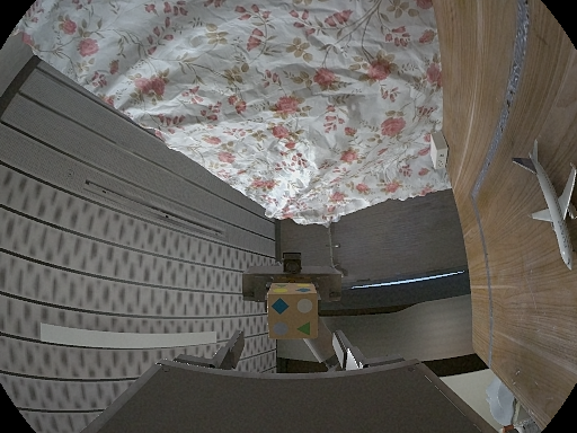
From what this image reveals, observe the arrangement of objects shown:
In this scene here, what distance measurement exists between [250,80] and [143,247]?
1.168m

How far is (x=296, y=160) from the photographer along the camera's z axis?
75.1 centimetres

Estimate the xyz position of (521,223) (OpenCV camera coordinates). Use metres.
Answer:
(0.375, 0.012, 0.233)

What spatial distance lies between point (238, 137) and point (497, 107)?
654 mm

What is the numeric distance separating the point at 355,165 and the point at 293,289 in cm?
62.4

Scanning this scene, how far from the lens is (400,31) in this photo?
0.324 meters

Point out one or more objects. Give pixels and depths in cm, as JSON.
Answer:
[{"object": "toy cube", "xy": [298, 308], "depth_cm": 21.3}, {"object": "toy airplane", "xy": [534, 168], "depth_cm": 15.1}, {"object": "white power socket box", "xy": [436, 143], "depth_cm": 62.1}]

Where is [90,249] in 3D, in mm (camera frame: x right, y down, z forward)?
(-1035, 174, 878)

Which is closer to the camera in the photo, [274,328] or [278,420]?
[278,420]

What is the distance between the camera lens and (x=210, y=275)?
1.600 metres

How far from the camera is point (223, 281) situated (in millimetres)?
1706

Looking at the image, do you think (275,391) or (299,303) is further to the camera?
(299,303)

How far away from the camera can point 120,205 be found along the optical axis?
107.9cm

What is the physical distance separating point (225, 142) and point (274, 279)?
0.520 meters

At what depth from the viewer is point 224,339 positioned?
1.561m

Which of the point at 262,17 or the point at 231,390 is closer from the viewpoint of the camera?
the point at 231,390

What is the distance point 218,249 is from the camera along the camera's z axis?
5.664 ft

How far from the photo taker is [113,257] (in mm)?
990
